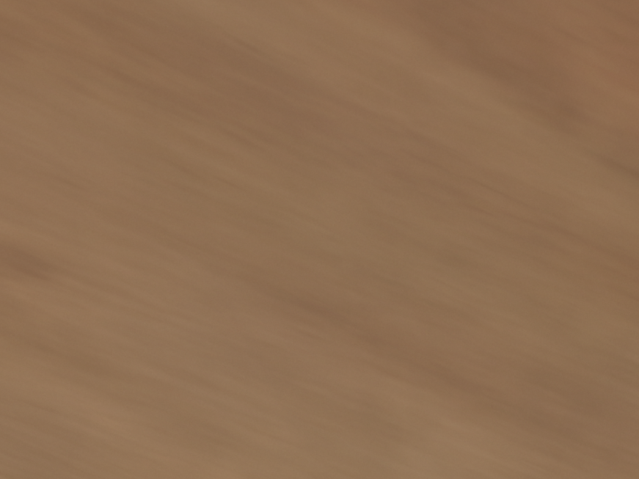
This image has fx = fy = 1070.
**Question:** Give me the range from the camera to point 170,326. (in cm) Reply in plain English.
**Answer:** It's 15.6 cm away.

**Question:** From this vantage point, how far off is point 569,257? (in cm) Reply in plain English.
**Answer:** That's 16.0 cm.

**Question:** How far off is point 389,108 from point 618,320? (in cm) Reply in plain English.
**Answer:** The distance is about 4.8 cm.

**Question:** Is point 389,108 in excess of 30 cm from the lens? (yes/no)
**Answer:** no

